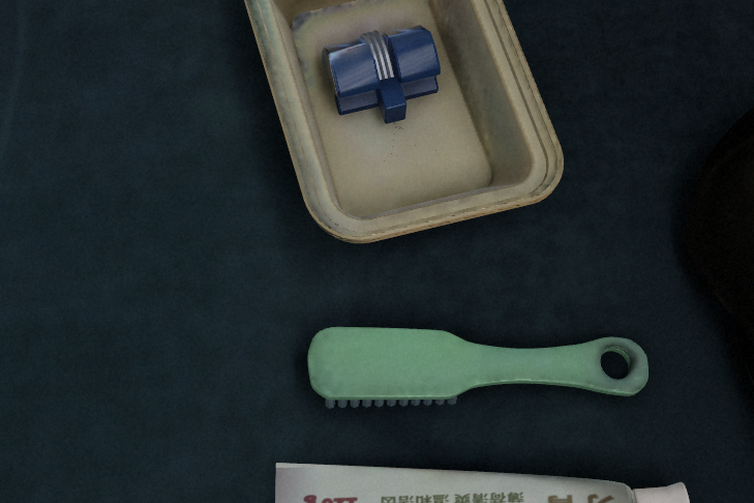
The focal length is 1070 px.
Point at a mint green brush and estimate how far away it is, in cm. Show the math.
Pixel: (356, 358)
Edges: (308, 368), (647, 358)
Apparent size = sqrt((647 - 308)^2 + (368 - 358)^2) = 339 px
Physical size ≈ 16.6 cm
Depth = focal length * physical size / apparent size = 1070 * 16.6 / 339 = 52.4 cm
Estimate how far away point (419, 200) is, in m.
0.558
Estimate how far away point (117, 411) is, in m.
0.501
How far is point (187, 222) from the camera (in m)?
0.546
